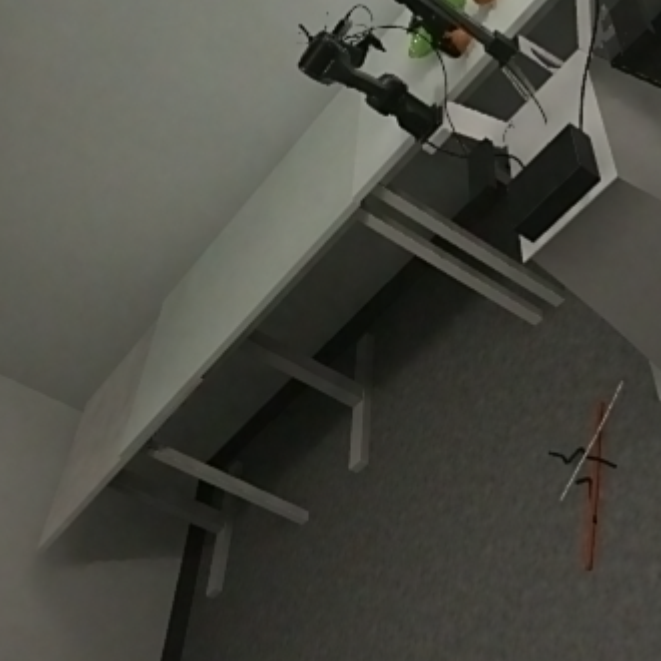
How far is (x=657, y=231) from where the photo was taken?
2.002 m

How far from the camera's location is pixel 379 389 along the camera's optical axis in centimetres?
391.3

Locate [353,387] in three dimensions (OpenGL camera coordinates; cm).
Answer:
(9.4, -21.1, -392.3)

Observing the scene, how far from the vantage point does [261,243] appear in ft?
11.233

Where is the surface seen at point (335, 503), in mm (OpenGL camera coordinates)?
(27, -617, -3794)

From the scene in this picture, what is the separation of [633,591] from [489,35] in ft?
4.286

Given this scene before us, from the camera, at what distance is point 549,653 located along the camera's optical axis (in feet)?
8.112

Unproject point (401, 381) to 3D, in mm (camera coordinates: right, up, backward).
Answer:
(267, -183, -3785)

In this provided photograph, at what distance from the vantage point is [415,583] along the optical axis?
122.20 inches

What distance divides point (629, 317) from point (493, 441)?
0.988m

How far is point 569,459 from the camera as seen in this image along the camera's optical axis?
8.842 ft

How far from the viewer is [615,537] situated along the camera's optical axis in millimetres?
2445

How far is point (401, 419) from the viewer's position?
3.649m

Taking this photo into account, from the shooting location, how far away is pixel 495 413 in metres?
3.139
